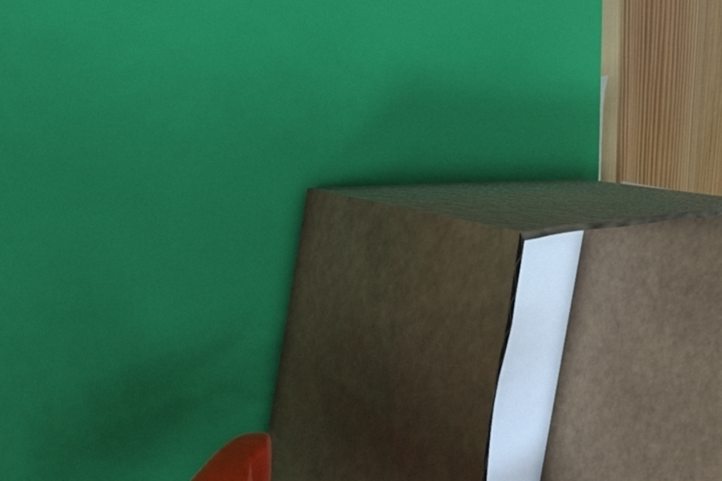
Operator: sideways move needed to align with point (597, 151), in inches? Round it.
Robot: 3 in to the right
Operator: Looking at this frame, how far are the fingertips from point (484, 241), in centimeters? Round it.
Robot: about 4 cm
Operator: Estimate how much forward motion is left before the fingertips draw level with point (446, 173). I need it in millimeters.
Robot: about 74 mm
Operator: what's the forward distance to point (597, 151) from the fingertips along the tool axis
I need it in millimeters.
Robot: about 125 mm
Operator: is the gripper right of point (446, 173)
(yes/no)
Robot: no
